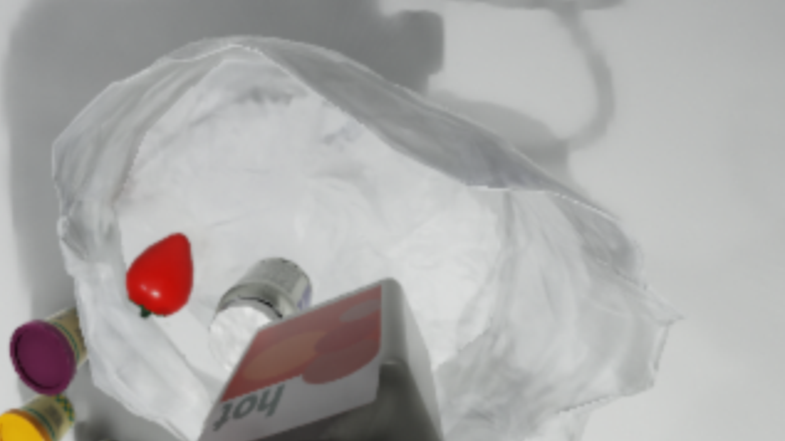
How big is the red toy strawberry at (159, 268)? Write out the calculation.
Actual size ≈ 4.5 cm
Opposite edges: (159, 240), (159, 316)
Size in the image = 316 - 240 = 76 px
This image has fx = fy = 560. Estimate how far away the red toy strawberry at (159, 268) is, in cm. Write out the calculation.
Depth = focal length × actual size / size in the image = 560 × 4.5 / 76 = 33.2 cm
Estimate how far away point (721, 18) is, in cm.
29.5
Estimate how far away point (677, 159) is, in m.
0.323
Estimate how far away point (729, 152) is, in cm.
31.9
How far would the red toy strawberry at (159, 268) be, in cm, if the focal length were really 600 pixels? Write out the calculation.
Depth = focal length × actual size / size in the image = 600 × 4.5 / 76 = 35.5 cm
